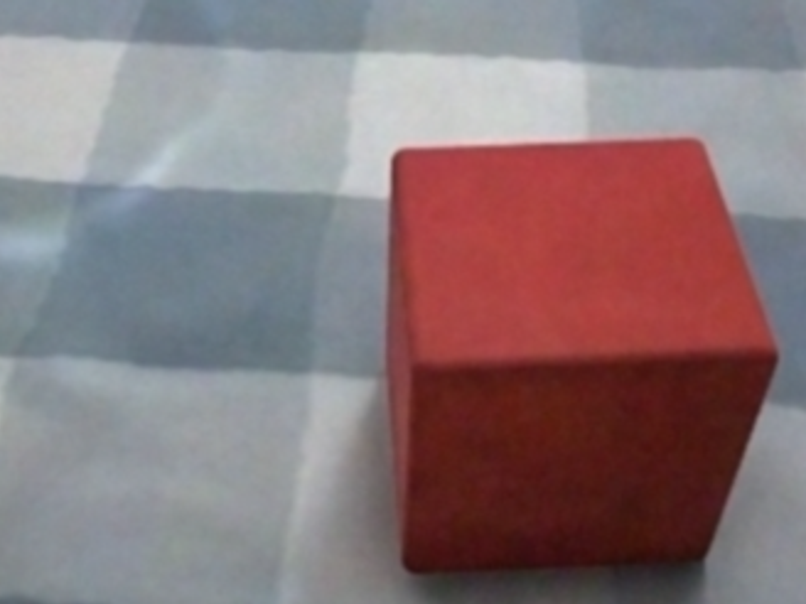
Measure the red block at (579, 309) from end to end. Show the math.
True size ≈ 6.7 cm
Edges: (572, 142), (591, 566)
Size in pixels = √((591 − 572)² + (566 − 142)²) = 424 px
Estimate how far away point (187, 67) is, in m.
0.303
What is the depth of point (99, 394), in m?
0.234
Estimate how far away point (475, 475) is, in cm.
18.7
